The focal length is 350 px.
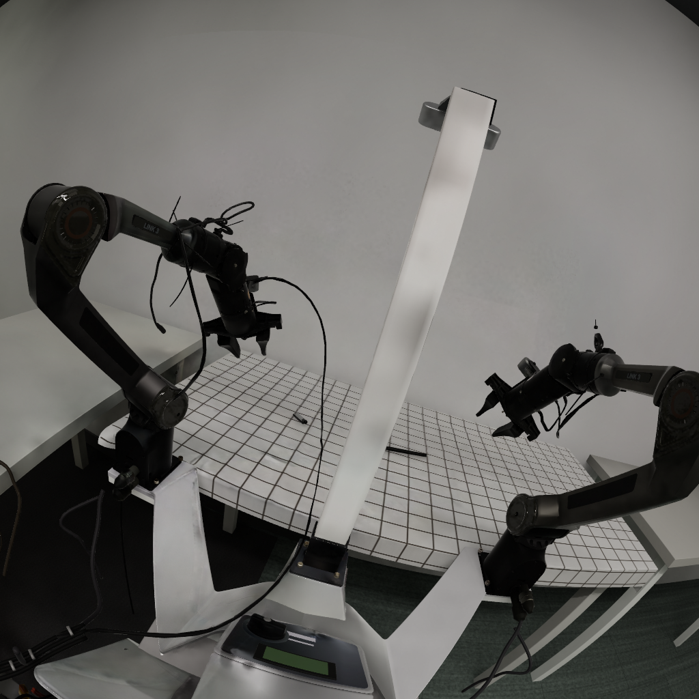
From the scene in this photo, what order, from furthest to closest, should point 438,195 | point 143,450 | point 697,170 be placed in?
1. point 697,170
2. point 143,450
3. point 438,195

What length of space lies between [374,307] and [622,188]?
931 millimetres

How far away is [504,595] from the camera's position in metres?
0.393

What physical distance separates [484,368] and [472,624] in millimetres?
1031

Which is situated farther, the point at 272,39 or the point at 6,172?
the point at 6,172

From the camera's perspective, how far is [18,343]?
0.618 m

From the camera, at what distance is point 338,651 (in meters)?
0.289

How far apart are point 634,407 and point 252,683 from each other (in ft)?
4.506

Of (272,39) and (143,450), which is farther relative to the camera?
(272,39)

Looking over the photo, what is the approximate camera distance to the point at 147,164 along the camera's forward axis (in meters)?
0.966

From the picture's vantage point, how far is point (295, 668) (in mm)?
229

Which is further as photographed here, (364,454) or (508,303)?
(508,303)

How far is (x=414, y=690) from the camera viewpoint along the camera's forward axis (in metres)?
0.286

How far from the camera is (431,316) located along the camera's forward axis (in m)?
0.300

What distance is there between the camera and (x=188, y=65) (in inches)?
33.56

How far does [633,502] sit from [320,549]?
365 millimetres

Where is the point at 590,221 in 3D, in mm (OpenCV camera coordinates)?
(749, -397, 841)

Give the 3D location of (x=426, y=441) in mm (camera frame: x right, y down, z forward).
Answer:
(197, 236, 853)

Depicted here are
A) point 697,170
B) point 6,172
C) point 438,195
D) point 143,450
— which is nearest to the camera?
point 438,195

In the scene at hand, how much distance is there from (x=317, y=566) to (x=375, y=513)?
181 mm

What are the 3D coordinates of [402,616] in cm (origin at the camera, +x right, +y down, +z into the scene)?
(19.8, 100.0, 101.5)

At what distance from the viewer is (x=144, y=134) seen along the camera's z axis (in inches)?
36.88

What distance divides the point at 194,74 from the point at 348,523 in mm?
1387
